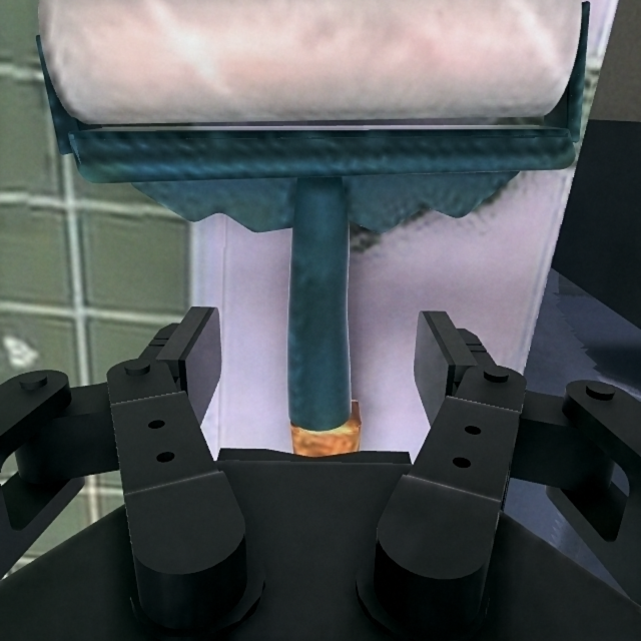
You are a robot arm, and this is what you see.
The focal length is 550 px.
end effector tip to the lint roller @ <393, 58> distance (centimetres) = 9
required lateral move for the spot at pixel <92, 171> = left
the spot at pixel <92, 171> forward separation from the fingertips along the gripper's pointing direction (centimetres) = 5
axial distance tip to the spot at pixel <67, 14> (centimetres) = 4
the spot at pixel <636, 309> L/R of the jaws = right
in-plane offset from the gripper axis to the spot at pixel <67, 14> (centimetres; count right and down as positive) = -7, -9
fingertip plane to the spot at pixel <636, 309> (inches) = 9
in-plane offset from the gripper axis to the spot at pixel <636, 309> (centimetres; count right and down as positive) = 23, 8
